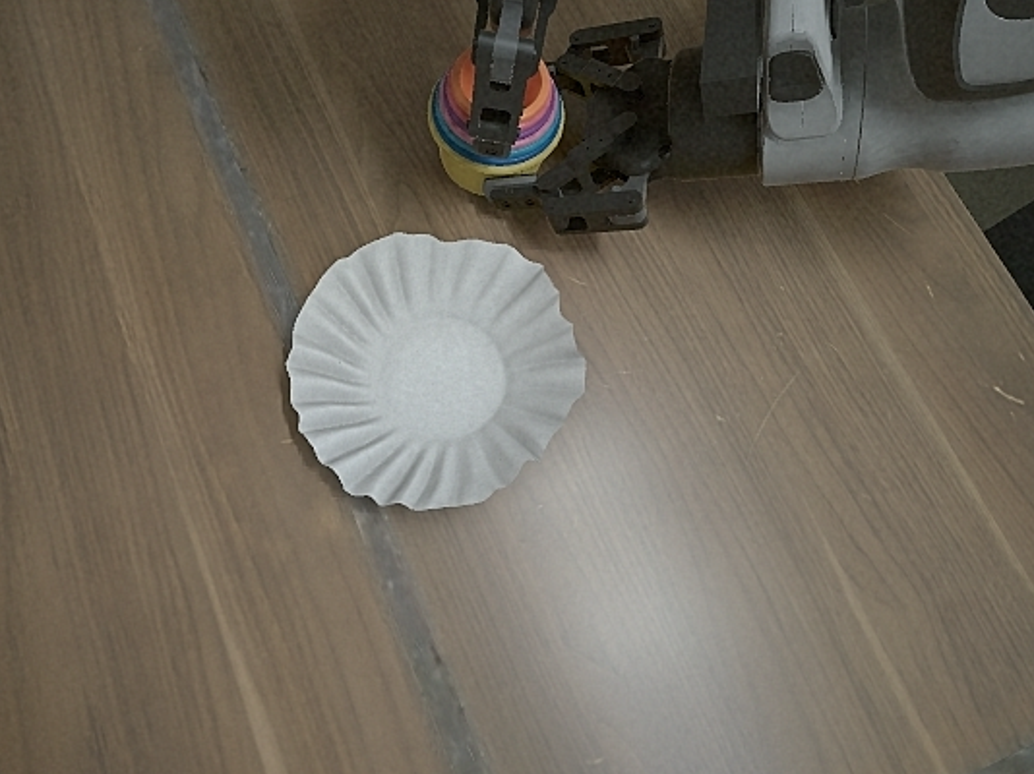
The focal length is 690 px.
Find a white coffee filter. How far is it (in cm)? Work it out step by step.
Pixel: (411, 337)
Opposite edges: (288, 357), (584, 390)
Size in the image = √((584 − 288)² + (390 − 357)²) = 298 px
Actual size ≈ 17.4 cm
Distance = focal length × actual size / size in the image = 690 × 17.4 / 298 = 40.3 cm
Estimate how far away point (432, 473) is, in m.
0.406
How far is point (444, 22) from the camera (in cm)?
51.1
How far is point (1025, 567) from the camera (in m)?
0.426
